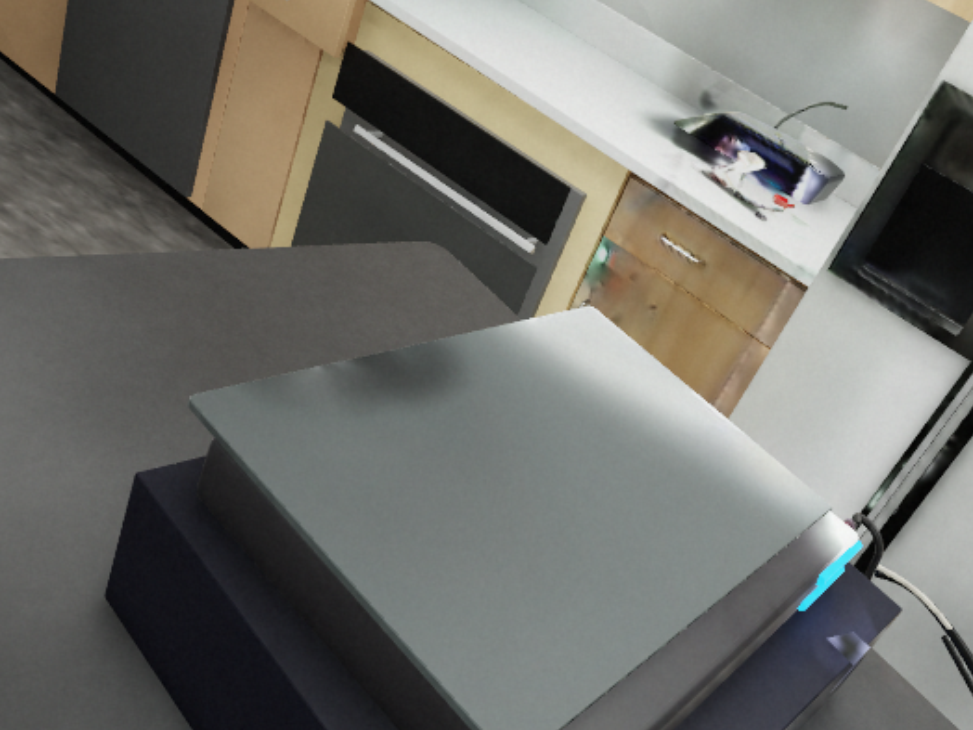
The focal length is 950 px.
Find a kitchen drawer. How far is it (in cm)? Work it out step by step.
Location: (712, 270)
Opposite edges: (684, 289), (720, 233)
Span in pixels = sqrt((720 - 684)^2 + (289 - 233)^2) = 67 px
True span: about 14.0 cm
Depth = focal length * true span / span in pixels = 950 * 14.0 / 67 = 198.5 cm
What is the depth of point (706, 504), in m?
0.589
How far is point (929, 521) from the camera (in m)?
1.656
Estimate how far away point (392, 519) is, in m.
0.458
